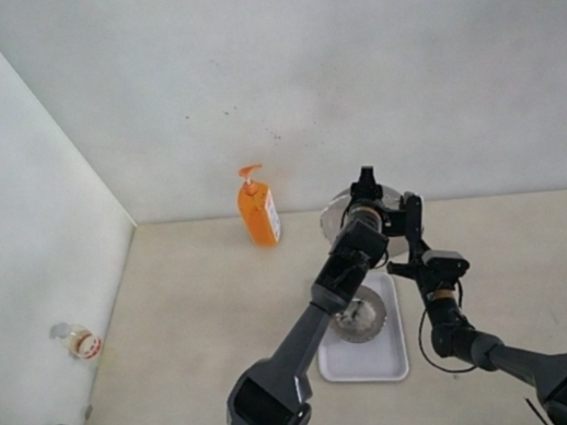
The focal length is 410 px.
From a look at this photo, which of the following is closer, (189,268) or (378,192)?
(378,192)

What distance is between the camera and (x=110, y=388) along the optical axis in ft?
3.30

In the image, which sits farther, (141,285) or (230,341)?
(141,285)

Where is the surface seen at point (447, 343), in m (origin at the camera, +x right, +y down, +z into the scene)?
(0.281, 0.227, 0.729)

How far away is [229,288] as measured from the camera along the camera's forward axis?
1.11 meters

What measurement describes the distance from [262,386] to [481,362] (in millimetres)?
356

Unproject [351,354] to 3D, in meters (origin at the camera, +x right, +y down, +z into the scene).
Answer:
(0.156, 0.328, 0.962)

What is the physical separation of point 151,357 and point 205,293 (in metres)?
0.21

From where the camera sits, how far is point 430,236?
3.643 feet

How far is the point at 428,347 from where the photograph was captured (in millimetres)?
949

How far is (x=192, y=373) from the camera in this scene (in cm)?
99.7

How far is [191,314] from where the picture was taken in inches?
42.82

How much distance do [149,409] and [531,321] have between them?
0.90m

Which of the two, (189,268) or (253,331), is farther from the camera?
(189,268)

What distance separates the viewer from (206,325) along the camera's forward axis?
106.3 centimetres

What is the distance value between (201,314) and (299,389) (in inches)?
24.01

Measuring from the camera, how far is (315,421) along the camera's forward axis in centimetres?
89.8

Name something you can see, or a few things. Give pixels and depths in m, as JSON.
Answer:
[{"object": "water bottle", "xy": [89, 350], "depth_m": 0.932}, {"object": "orange soap bottle", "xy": [251, 205], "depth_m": 1.014}]
